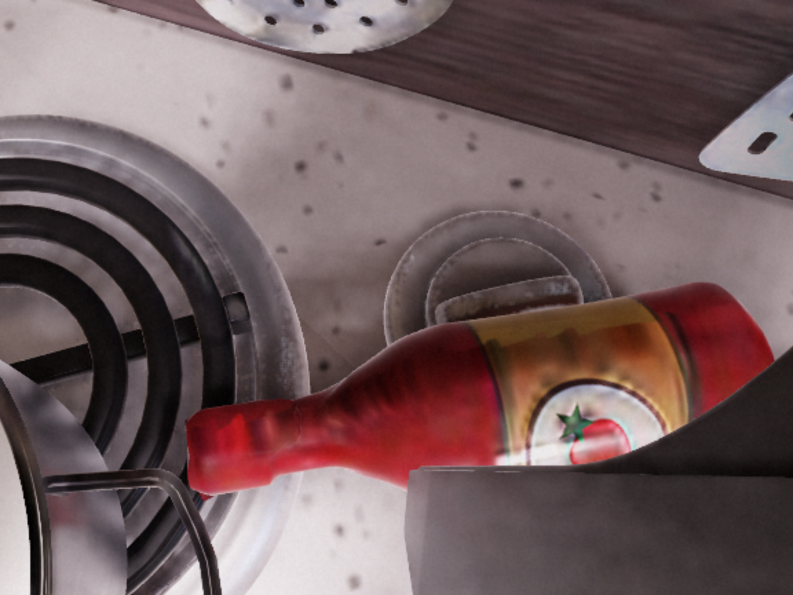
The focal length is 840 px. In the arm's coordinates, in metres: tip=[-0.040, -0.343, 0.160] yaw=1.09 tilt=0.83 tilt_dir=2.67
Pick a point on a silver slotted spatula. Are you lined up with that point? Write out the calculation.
Silver slotted spatula: pixel (723, 145)
Going straight down, the gripper lands at: (236, 516)
Gap right in the image ≈ 0.100 m
Gap up in the image ≈ 0.072 m
Image right, in the arm's axes = (cos(yaw), sin(yaw)) = (cos(1.09), sin(1.09)) = (0.462, 0.887)
Image up, in the arm's axes = (-sin(yaw), cos(yaw)) = (-0.887, 0.462)
Move = gap right · image right + gap up · image up = 0.100 · (0.462, 0.887) + 0.072 · (-0.887, 0.462) = (-0.018, 0.122) m
New position = tip + move = (-0.040, -0.343) + (-0.018, 0.122) = (-0.058, -0.221) m
Distance to move = √((-0.018)² + 0.122²) = 0.123 m
Lined up (within 0.02 m)? 0.123 ≥ 0.02, so no
